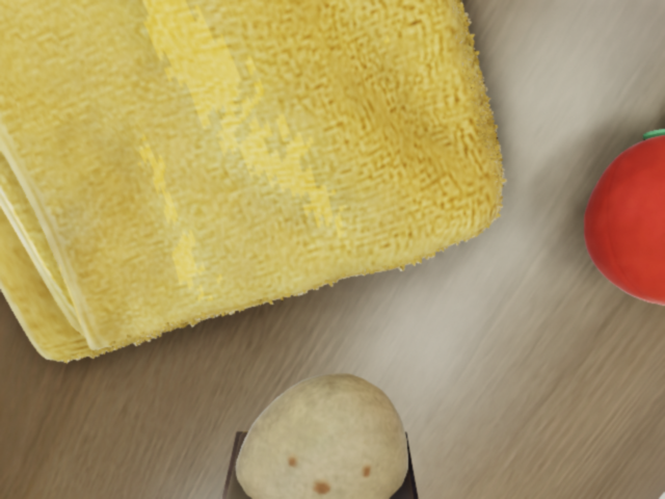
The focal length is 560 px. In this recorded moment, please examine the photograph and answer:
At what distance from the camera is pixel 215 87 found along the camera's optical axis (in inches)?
6.51

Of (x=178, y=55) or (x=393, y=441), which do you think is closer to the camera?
(x=393, y=441)

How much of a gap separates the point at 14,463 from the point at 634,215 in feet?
0.845

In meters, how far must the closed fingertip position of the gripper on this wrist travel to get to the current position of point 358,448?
0.033

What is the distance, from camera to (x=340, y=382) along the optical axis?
4.95 inches

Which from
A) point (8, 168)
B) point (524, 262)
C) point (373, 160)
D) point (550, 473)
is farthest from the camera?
point (550, 473)

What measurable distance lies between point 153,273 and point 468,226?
10.5 centimetres

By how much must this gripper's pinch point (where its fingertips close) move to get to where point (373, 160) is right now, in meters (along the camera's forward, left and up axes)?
(0.015, -0.014, 0.080)

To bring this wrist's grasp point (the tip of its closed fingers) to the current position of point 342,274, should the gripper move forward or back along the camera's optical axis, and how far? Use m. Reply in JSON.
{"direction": "forward", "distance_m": 0.028}

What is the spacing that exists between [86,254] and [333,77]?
9.8 centimetres

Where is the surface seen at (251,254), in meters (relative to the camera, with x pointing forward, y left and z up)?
(0.175, 0.025, -0.001)

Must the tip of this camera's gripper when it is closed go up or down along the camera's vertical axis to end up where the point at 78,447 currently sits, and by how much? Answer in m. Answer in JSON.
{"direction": "down", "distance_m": 0.029}

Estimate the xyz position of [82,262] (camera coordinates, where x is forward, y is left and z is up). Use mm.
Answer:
(183, 82, -4)

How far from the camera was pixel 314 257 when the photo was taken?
0.172m

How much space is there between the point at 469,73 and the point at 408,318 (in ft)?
0.301

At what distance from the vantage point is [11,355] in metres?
0.222

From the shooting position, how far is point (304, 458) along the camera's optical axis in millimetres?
115

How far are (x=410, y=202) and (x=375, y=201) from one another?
10mm

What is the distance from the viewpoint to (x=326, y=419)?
0.386 feet

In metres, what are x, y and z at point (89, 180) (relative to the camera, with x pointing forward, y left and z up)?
(0.181, 0.079, 0.022)

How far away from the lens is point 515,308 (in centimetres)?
21.2

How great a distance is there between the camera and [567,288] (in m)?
0.209

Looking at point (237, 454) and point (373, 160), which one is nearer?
point (237, 454)

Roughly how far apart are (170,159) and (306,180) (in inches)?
1.82

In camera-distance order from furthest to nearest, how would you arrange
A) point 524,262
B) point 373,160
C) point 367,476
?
point 524,262 > point 373,160 > point 367,476

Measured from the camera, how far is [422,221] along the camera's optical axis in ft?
0.536

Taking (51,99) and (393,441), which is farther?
(51,99)
